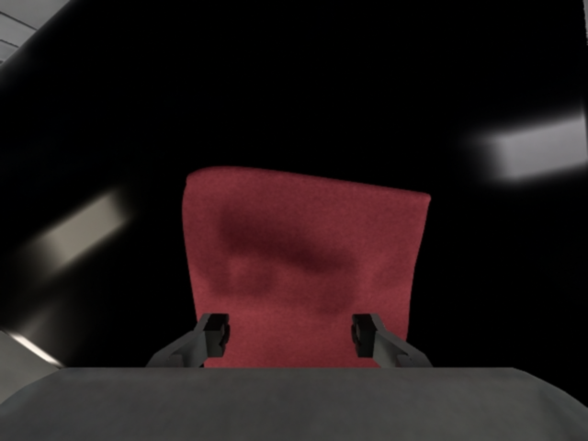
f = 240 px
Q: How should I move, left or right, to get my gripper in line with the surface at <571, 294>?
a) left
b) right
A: b)
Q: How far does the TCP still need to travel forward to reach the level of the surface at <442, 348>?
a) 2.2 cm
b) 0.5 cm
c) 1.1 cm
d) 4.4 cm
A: d)
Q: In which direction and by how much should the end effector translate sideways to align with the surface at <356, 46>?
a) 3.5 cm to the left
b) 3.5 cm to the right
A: b)
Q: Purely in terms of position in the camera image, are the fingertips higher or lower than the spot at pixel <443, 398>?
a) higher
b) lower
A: a)
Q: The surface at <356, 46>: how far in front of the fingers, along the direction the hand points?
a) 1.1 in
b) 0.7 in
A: b)
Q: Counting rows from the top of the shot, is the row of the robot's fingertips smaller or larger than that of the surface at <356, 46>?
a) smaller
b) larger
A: b)
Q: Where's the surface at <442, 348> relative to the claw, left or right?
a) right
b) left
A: a)
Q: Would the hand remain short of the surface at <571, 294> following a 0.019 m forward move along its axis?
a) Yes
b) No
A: a)
